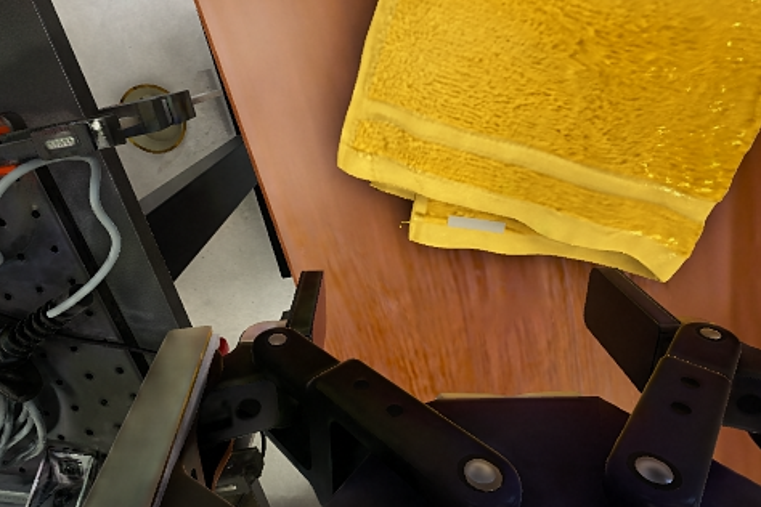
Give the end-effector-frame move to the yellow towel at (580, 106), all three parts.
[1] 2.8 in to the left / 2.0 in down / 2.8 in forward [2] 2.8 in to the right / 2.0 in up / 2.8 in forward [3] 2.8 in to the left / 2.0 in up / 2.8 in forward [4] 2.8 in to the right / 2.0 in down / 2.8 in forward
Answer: [2]
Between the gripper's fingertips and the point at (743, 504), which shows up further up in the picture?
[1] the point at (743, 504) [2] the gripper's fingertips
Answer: [2]
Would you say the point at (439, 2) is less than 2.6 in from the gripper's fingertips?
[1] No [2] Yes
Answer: [1]
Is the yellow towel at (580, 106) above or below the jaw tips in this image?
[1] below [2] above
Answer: [2]
